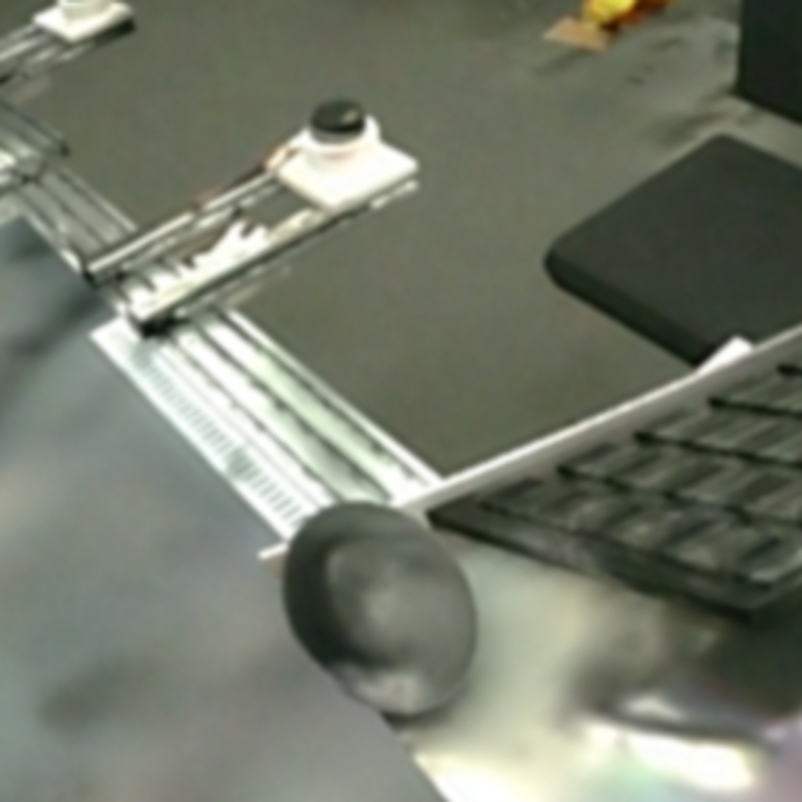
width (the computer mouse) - 5.6 cm.
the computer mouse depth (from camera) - 30.0 cm.
